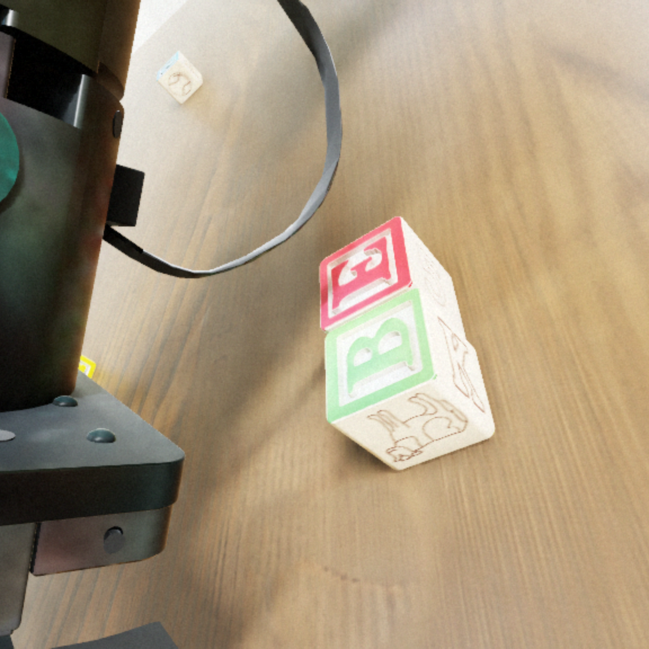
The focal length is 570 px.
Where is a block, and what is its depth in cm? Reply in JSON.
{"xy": [391, 361], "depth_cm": 13.4}
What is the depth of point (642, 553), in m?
0.11
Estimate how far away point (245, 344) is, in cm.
23.7
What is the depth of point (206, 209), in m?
0.35
